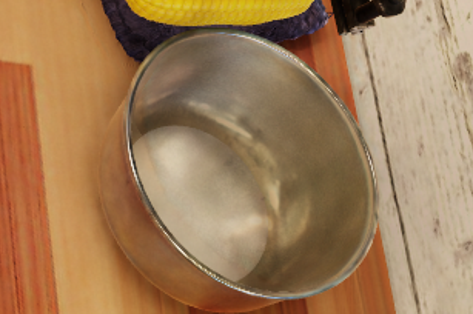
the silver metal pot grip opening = 11.7 cm
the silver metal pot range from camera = 77.4 cm
